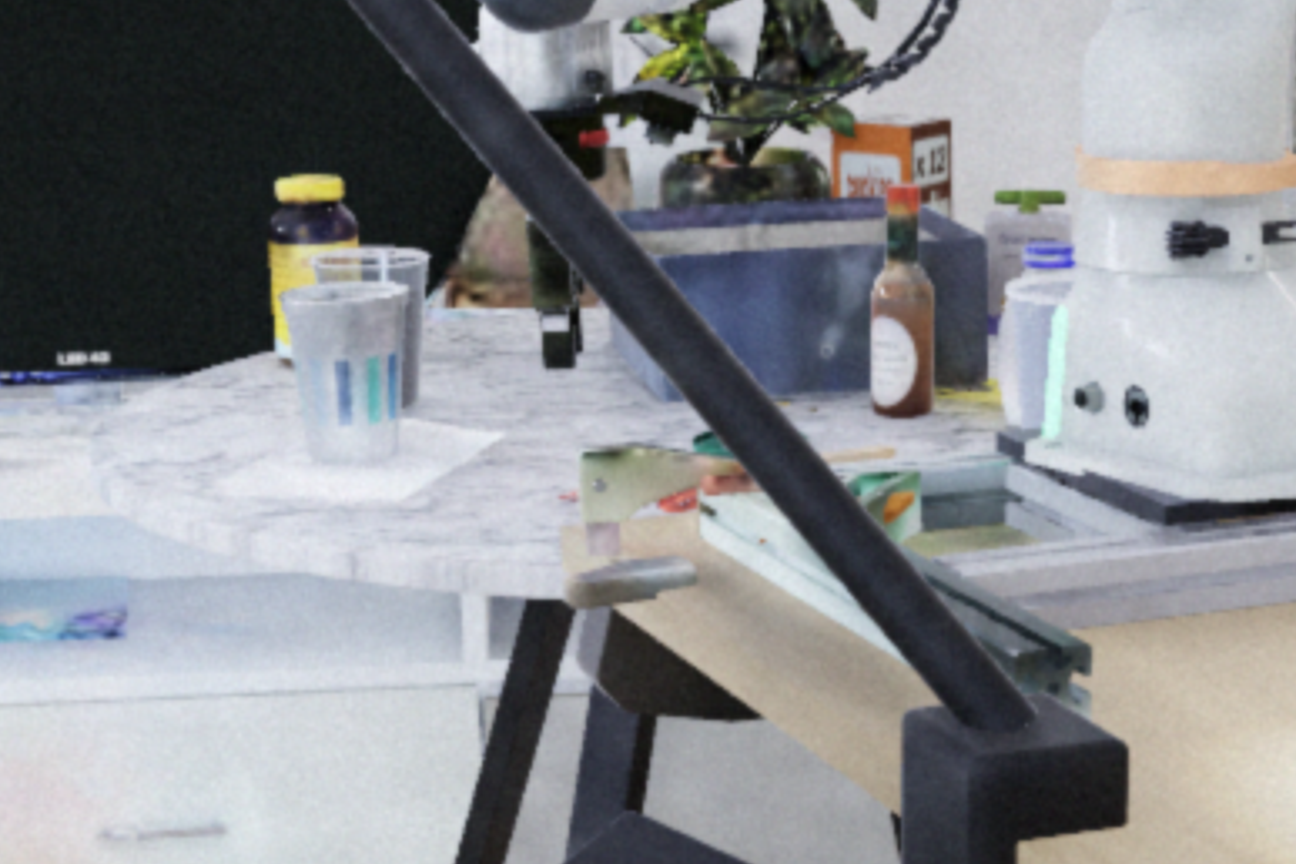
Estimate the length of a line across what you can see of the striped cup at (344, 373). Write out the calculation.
Physical size ≈ 7.7 cm
Edges: (294, 373), (401, 373)
Apparent size = 401 - 294 = 107 px
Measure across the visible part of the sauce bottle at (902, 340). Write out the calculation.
Physical size ≈ 15.5 cm
Edges: (902, 214), (902, 418)
Apparent size = 418 - 214 = 204 px
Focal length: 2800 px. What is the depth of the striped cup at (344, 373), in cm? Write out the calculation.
Distance from the camera = focal length * physical size / apparent size = 2800 * 7.7 / 107 = 201.5 cm
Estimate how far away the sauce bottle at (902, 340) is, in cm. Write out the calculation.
Distance from the camera = focal length * physical size / apparent size = 2800 * 15.5 / 204 = 212.7 cm
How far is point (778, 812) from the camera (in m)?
2.840
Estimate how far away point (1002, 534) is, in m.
1.604
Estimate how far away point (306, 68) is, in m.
2.874
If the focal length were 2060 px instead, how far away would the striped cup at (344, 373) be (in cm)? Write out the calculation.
Distance from the camera = focal length * physical size / apparent size = 2060 * 7.7 / 107 = 148.2 cm
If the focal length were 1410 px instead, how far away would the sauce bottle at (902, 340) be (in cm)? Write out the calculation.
Distance from the camera = focal length * physical size / apparent size = 1410 * 15.5 / 204 = 107.1 cm
